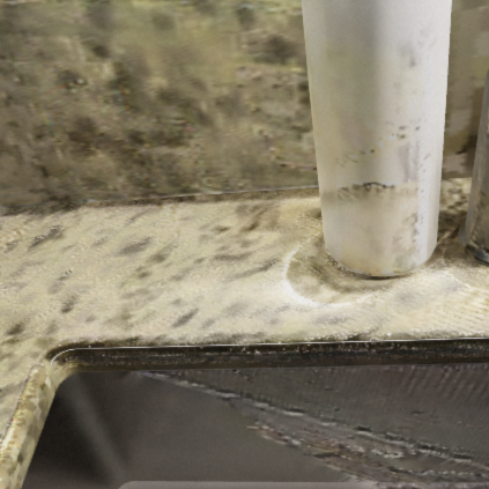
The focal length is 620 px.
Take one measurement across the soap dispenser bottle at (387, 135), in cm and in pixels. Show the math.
Physical size ≈ 6.3 cm
Edge pixels: (314, 135), (443, 135)
Apparent size = 443 − 314 = 129 px
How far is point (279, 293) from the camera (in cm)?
35.4
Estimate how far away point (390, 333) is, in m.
0.321
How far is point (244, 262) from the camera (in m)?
0.377
